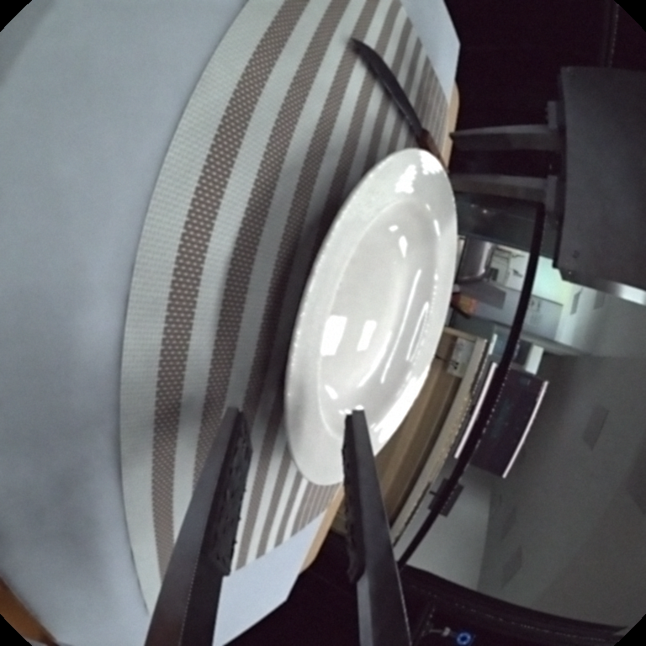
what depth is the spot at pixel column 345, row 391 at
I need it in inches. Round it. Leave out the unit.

8

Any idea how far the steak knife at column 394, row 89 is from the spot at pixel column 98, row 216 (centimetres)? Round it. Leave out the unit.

18

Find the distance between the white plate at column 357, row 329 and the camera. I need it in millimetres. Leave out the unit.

184

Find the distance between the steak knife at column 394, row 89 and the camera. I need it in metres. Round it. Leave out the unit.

0.14

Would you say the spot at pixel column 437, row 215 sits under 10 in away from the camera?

Yes.

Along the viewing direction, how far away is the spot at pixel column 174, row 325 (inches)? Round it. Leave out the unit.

4

